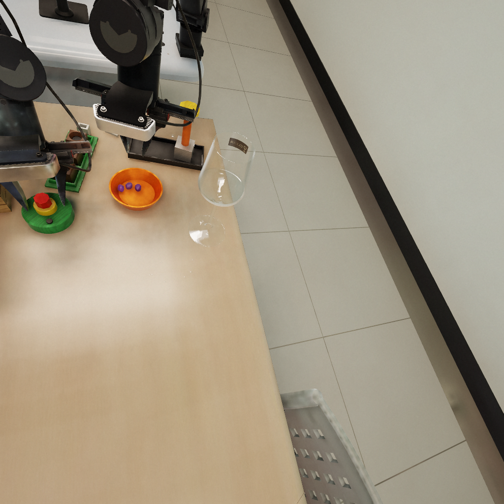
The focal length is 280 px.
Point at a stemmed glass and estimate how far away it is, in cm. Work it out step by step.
Pixel: (226, 184)
Edge pixels: (197, 183), (243, 195)
Apparent size = sqrt((243 - 197)^2 + (195 - 183)^2) = 48 px
Actual size ≈ 7.1 cm
Depth = focal length * actual size / apparent size = 280 * 7.1 / 48 = 41.4 cm
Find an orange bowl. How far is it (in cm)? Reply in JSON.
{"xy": [139, 204], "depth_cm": 54.2}
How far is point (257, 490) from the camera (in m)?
0.399
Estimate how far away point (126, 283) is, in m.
0.472
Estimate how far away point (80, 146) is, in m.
0.435
